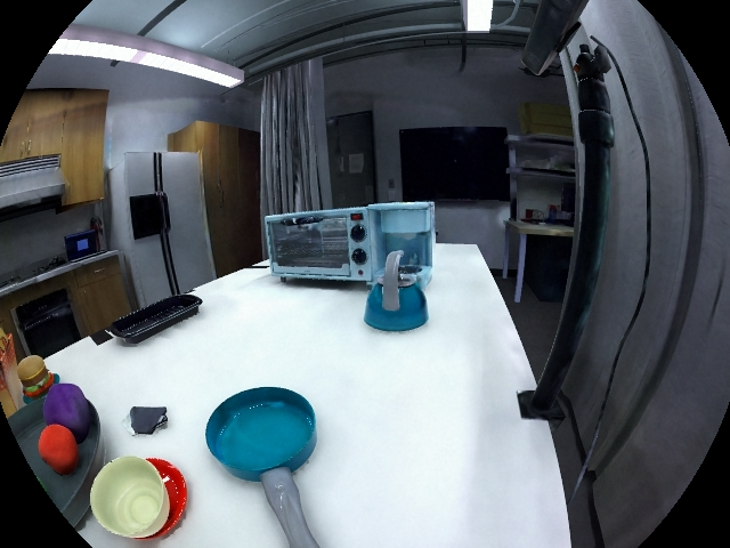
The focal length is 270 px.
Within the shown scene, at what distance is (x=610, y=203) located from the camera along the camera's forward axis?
27.68 inches

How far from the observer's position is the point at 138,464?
12.9 centimetres

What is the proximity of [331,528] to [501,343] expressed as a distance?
0.351 meters

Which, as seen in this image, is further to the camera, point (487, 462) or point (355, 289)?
point (355, 289)

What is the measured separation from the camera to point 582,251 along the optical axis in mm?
177

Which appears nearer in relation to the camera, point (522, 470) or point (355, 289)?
point (522, 470)

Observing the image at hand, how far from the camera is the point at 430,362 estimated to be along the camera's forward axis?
35.2 cm

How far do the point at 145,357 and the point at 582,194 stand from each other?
159.4cm

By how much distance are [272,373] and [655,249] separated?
1001 millimetres

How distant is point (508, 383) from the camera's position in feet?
0.930

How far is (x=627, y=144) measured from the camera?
510 millimetres

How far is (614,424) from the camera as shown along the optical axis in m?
0.514

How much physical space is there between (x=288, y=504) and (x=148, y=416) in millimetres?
230

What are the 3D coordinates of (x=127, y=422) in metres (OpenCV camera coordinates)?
(-0.298, 0.187, 0.200)

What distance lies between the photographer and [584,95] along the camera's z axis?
0.442 feet

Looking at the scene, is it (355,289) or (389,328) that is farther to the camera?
(355,289)

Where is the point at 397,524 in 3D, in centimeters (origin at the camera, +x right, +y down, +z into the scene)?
(2.4, 18.7, 13.6)
